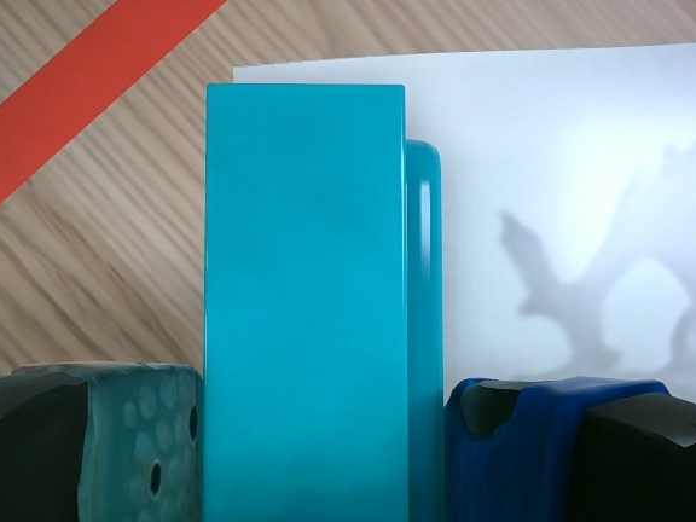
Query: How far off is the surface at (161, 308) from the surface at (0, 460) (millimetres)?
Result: 186
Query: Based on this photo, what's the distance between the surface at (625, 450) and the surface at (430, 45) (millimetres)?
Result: 201
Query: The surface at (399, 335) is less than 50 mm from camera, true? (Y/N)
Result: N.
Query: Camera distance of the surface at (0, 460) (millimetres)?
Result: 67
